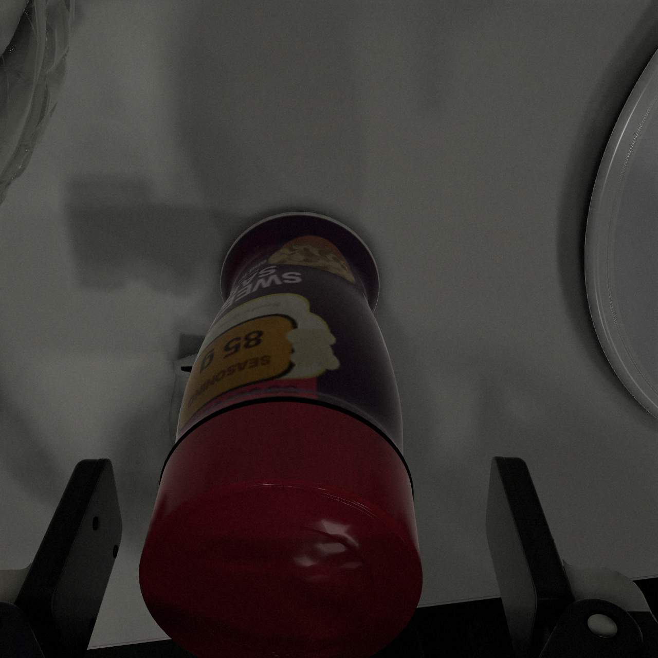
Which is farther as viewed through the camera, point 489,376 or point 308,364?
point 489,376

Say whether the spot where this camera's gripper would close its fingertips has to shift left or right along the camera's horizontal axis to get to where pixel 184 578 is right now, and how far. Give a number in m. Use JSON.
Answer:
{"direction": "left", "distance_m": 0.019}

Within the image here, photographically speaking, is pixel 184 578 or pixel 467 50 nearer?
pixel 184 578

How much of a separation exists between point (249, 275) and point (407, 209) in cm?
5.5

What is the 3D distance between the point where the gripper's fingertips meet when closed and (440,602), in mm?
173

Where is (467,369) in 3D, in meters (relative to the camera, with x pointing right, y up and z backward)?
(0.047, -0.014, -0.250)

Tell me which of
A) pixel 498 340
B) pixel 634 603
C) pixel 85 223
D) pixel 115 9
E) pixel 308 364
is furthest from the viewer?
pixel 498 340

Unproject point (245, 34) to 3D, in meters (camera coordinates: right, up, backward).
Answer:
(-0.022, 0.078, -0.197)

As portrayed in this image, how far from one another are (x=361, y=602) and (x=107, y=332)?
0.145 metres

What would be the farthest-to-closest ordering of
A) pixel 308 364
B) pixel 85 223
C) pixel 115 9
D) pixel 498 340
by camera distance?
pixel 498 340 > pixel 85 223 > pixel 115 9 > pixel 308 364

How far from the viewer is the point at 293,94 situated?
0.205 metres

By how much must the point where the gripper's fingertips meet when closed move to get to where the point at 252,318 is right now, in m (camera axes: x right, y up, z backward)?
(-0.012, 0.032, 0.002)

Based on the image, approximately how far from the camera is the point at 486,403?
0.844 feet

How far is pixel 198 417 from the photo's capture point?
0.467 feet

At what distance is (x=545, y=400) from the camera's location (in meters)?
0.257

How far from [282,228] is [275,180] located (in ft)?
0.050

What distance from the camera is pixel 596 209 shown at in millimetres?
209

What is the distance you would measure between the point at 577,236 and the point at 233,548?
15.3 cm

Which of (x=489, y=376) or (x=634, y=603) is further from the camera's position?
(x=489, y=376)

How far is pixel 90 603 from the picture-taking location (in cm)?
13.8

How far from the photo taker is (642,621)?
118mm

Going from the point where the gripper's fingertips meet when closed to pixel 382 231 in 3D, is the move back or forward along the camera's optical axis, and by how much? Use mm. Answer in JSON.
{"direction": "forward", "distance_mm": 60}

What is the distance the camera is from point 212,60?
200 millimetres

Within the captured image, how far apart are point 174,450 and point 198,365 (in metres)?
0.027

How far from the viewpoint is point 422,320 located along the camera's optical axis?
9.48 inches

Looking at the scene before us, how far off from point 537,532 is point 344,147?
0.407 ft

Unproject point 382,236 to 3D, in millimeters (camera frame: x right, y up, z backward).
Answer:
(16, 28, -226)
